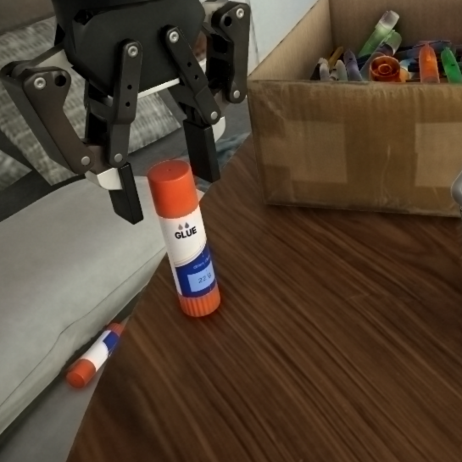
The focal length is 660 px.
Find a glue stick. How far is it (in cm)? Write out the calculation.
Pixel: (200, 275)
Opposite edges: (171, 267), (211, 257)
Apparent span = √((211 − 171)² + (267 − 257)²) = 41 px
Actual span ≈ 2.6 cm
Distance = focal length × actual span / apparent span = 660 × 2.6 / 41 = 41.9 cm
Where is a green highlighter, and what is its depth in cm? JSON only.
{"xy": [452, 75], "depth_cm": 53.8}
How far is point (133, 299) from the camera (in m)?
1.09
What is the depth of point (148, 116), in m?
1.78
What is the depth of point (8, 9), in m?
1.85
